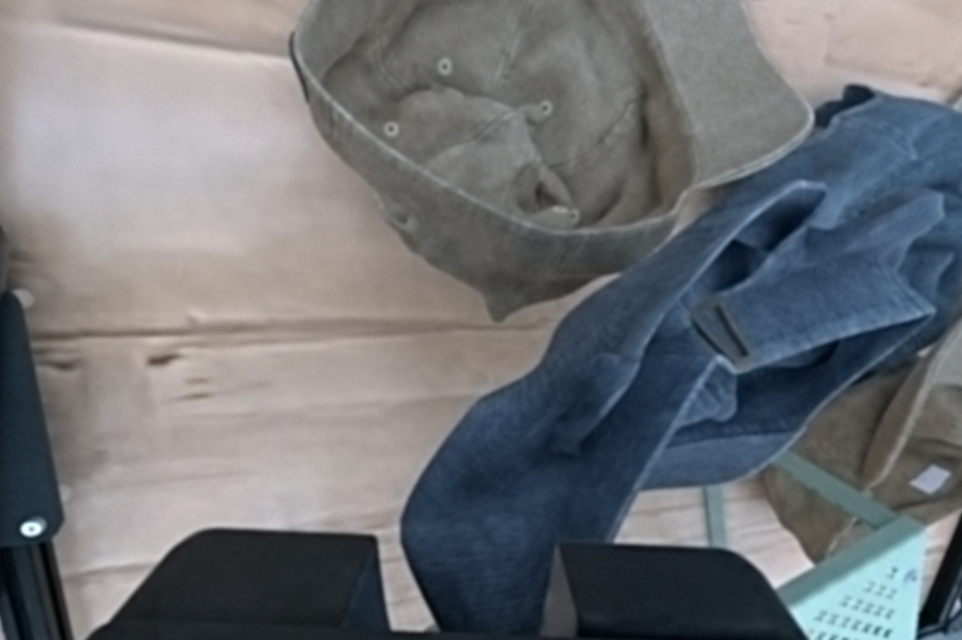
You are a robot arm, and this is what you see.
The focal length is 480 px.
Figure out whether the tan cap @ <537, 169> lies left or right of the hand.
right
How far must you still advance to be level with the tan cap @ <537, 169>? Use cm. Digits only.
13.7
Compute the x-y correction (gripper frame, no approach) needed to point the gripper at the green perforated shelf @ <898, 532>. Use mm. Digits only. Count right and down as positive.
219, 48
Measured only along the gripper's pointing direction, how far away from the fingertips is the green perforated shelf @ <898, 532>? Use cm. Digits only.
9.9
